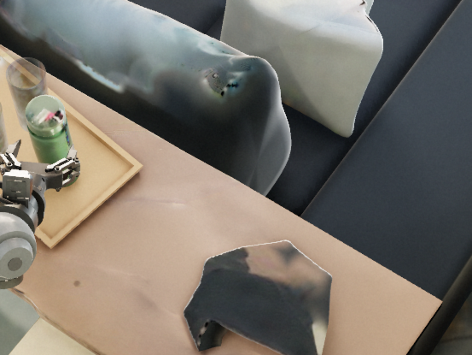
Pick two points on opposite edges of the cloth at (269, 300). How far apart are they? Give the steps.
Physical size ≈ 23.3 cm
Endpoints: (196, 288), (329, 310)
Size in pixels = √((329 − 196)² + (310 − 288)²) = 135 px
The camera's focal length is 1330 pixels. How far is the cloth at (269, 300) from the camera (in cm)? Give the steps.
Distance = focal length × physical size ÷ size in pixels = 1330 × 23.3 ÷ 135 = 229.5 cm
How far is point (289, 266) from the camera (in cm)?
224.6
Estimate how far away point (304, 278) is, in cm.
221.8
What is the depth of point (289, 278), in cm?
223.1
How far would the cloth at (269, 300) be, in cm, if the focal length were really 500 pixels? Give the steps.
Distance = focal length × physical size ÷ size in pixels = 500 × 23.3 ÷ 135 = 86.3 cm
